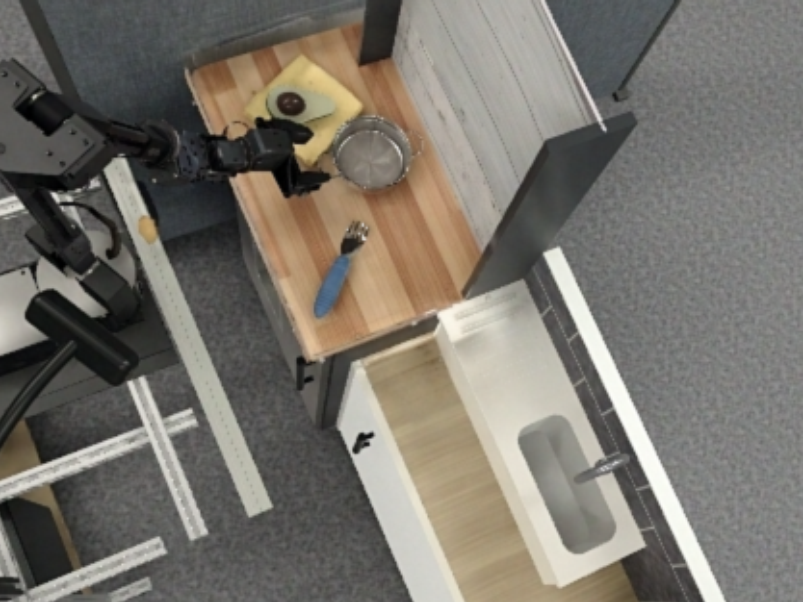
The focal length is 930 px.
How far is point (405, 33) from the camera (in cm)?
113.9
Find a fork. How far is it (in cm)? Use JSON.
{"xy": [339, 268], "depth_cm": 113.0}
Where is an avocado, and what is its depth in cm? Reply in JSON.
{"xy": [301, 102], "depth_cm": 113.6}
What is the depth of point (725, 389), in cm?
188.1
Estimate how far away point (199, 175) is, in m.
0.979
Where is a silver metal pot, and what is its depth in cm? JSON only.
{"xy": [364, 154], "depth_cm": 118.3}
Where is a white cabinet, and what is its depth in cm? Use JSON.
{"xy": [380, 443], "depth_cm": 127.8}
